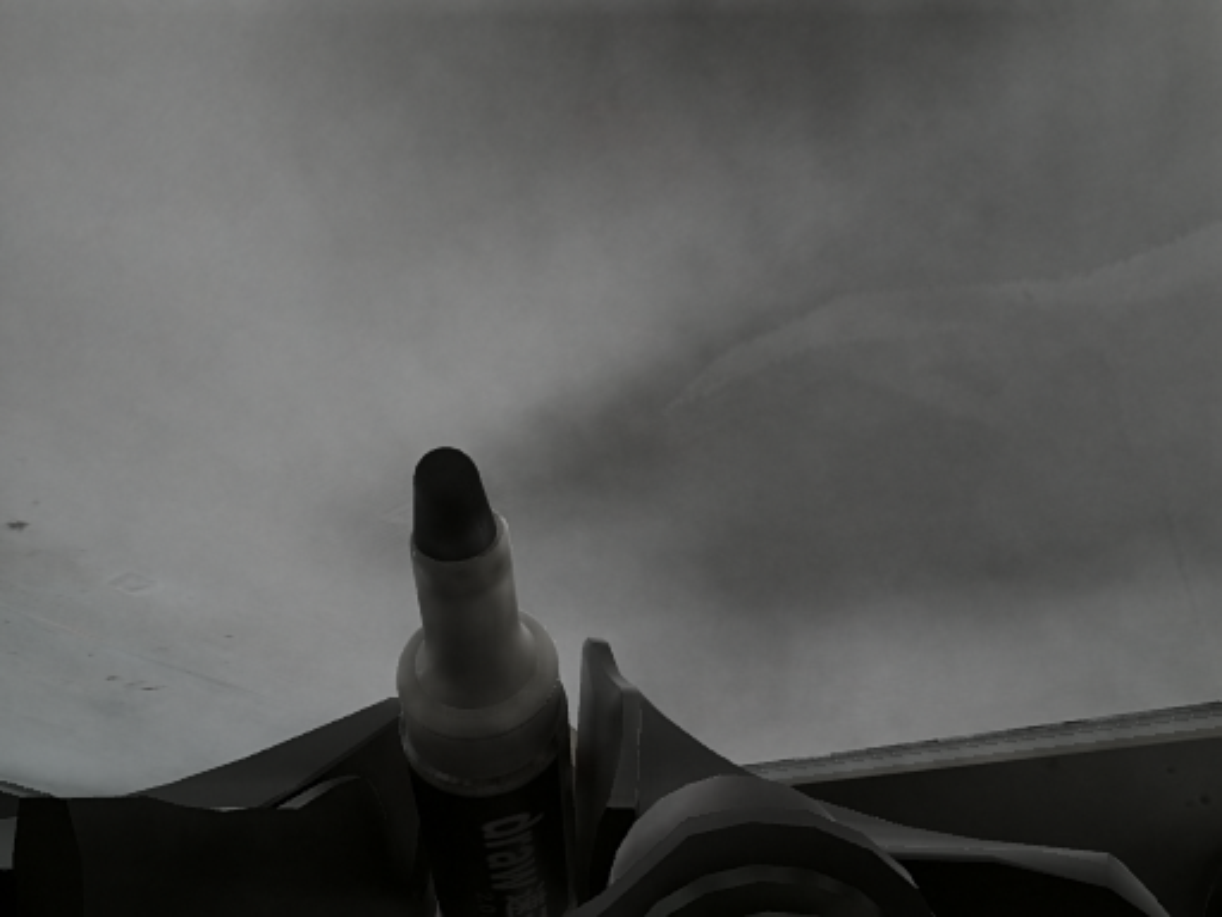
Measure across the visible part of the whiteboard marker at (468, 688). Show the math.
Actual size ≈ 1.3 cm
Edge pixels: (401, 702), (558, 670)
Apparent size = √((558 - 401)² + (702 - 670)²) = 160 px
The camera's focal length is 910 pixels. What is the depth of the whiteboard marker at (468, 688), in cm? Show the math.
Distance from the camera = focal length · actual size / apparent size = 910 · 1.3 / 160 = 7.4 cm
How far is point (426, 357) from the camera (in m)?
0.149
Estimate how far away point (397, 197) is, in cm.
12.3
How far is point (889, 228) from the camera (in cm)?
11.6
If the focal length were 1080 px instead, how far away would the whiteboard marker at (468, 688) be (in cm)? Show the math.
Distance from the camera = focal length · actual size / apparent size = 1080 · 1.3 / 160 = 8.8 cm
